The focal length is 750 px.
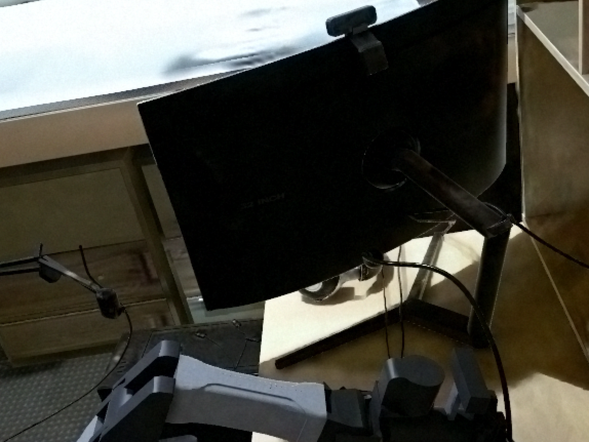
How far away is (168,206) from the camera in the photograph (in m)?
2.491

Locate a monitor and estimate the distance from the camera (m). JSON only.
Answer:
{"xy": [315, 179], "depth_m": 1.239}

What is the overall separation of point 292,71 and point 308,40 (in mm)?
1047

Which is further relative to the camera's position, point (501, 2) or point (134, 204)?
point (134, 204)

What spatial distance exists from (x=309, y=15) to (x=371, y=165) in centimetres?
104.5

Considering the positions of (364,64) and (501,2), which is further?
(501,2)

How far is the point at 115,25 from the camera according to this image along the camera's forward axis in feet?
7.333

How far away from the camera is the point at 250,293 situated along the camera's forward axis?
1.350 meters

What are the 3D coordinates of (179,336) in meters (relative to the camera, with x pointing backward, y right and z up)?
(-2.055, -0.310, -0.313)

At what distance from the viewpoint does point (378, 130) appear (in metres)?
1.244

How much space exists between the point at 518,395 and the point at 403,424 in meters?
0.388

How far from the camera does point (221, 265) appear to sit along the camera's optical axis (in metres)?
1.302

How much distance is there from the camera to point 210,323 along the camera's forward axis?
6.819ft

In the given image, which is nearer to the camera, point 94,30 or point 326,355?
point 326,355

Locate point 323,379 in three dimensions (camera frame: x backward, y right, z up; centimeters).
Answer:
(-133.5, 5.2, -28.3)

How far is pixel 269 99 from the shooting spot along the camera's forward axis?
1.172 meters

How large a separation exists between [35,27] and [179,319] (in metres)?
1.094

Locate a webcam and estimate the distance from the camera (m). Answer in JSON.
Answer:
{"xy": [374, 62], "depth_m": 1.200}

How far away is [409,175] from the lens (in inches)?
48.66
